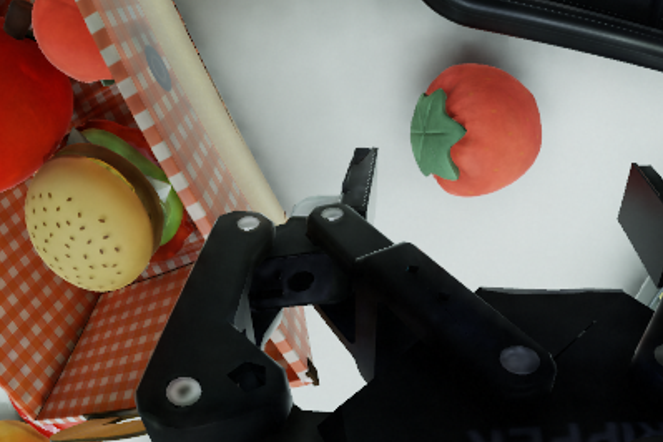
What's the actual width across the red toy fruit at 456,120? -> 53mm
